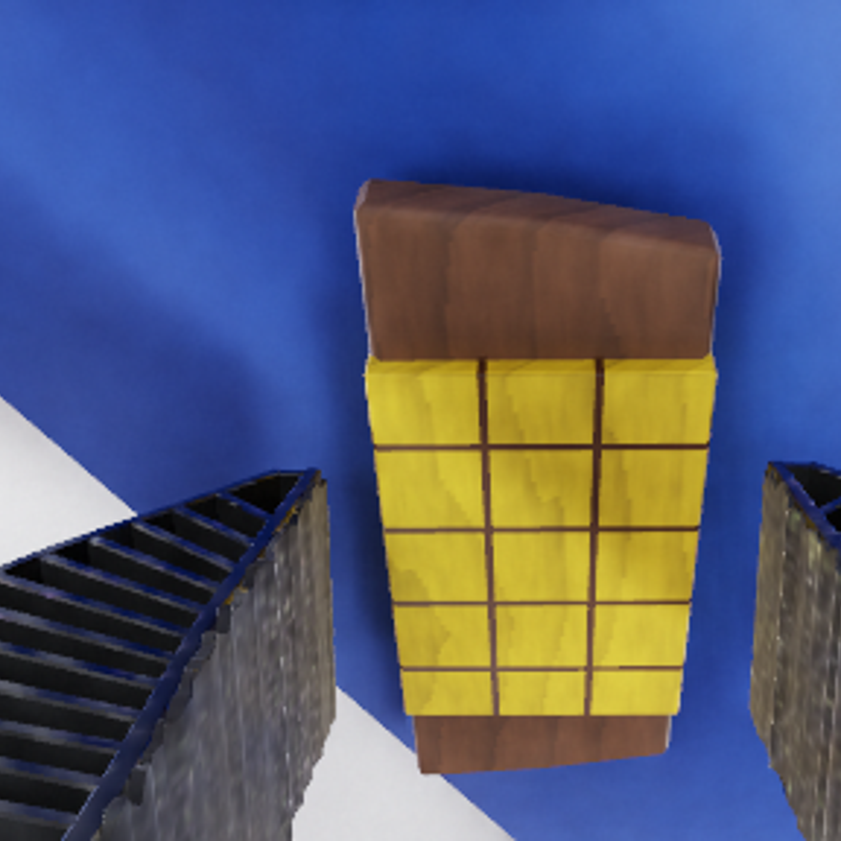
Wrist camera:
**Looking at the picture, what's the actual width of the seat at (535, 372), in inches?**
Roughly 1.2in.

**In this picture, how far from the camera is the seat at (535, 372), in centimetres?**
About 9.5cm from the camera.

